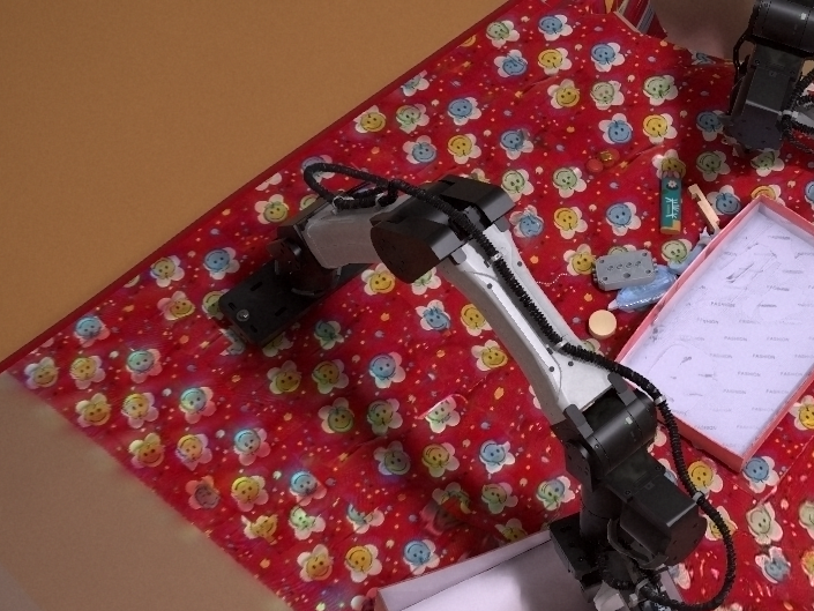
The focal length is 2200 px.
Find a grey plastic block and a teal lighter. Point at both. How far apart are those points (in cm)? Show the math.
Grey plastic block: at (613, 270), depth: about 238.7 cm
Teal lighter: at (670, 181), depth: about 245.8 cm
Difference in the image plane: about 12.2 cm
Depth difference = 245.8 - 238.7 = 7.1 cm
Total distance = sqrt(difference in the image plane^2 + depth difference^2) = sqrt(12.2^2 + 7.1^2) = 14.1 cm
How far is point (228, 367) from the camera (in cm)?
233.2
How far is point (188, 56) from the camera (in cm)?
300.0
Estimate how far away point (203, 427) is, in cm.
229.9
